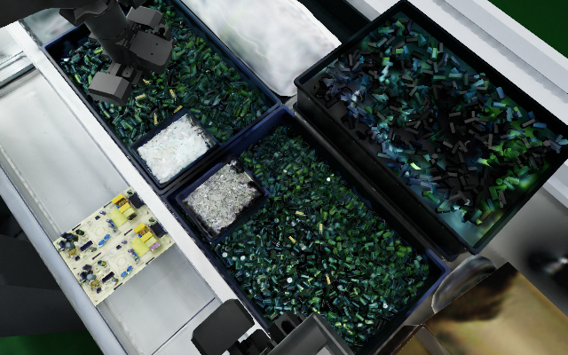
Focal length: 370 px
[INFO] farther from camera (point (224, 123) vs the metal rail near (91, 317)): point (224, 123)
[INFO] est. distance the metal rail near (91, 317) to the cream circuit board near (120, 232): 129 mm
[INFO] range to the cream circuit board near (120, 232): 595 mm
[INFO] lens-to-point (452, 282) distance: 579 mm
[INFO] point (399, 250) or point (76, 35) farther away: point (76, 35)
